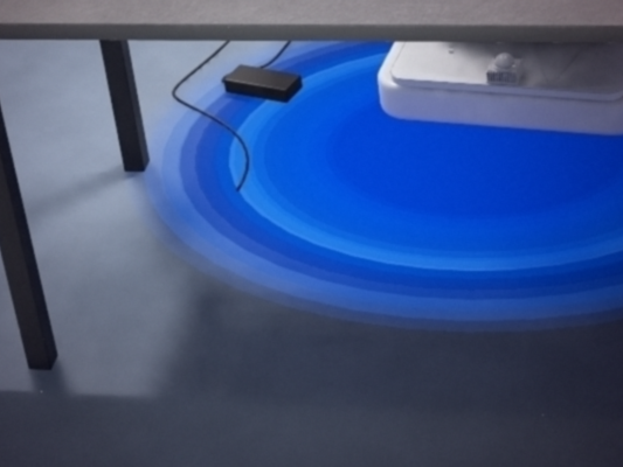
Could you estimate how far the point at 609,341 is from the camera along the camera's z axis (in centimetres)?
359.9

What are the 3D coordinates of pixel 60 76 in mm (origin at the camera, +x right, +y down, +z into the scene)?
(-574, -359, 4596)

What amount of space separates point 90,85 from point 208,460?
53.22 inches

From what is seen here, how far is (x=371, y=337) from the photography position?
3.68 meters

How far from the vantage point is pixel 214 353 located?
369.5 cm

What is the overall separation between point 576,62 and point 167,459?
4.162 feet

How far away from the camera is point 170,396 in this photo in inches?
141.95

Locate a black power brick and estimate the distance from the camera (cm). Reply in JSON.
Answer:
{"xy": [281, 88], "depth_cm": 436.8}

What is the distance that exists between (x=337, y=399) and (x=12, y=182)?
68.4cm

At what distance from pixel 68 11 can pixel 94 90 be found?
4.285ft

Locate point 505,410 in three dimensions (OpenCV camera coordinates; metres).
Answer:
(0.335, 0.306, 3.476)

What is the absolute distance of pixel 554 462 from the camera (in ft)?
11.00

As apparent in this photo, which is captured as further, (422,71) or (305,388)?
(422,71)

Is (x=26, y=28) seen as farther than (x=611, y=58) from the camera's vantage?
No

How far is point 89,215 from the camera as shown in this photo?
4.11 meters

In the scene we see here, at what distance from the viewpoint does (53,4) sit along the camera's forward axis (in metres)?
3.25

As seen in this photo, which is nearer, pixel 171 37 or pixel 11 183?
pixel 171 37

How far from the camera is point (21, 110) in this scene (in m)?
4.49
